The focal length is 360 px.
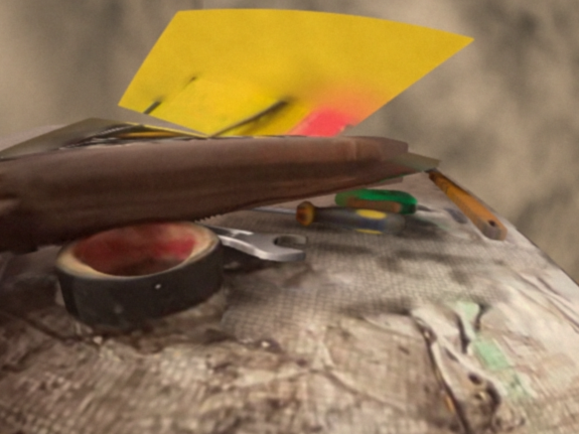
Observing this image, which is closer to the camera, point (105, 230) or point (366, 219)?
point (105, 230)

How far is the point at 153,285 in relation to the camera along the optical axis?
91 mm

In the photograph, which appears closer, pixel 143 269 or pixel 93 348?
pixel 93 348

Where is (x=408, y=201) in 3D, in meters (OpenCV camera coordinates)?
(0.084, -0.011, 0.241)

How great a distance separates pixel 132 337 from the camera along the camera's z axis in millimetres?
90

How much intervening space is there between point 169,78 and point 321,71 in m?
0.133

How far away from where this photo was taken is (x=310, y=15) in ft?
0.664

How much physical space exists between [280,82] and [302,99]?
2.0 cm

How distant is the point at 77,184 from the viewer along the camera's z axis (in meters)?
0.113

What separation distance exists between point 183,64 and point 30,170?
0.191 metres

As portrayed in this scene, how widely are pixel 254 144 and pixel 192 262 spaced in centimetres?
8.0

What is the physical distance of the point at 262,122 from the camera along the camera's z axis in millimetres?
253

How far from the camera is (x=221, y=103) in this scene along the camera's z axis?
0.853ft

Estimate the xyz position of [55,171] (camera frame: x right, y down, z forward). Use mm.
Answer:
(-82, -17, 106)

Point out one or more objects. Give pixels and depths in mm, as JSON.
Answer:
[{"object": "silver wrench", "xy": [254, 240], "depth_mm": 175}, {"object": "flat yellow panel", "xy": [240, 51], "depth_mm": 234}]

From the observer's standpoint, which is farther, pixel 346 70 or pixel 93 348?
pixel 346 70

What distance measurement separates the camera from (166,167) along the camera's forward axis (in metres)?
0.137

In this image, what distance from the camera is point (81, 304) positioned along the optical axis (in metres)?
0.087
